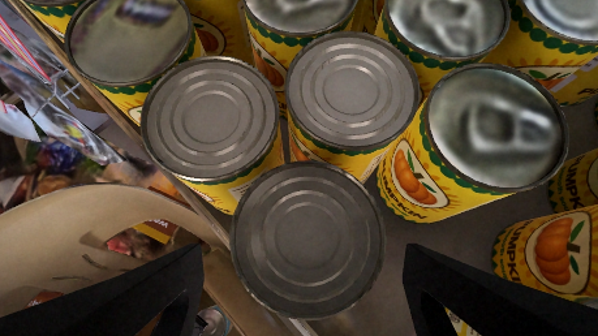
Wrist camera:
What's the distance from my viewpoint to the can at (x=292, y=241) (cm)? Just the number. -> 11.8
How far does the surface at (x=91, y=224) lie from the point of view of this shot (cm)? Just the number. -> 47.9
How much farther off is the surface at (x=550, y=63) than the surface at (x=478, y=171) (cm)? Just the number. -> 3.1
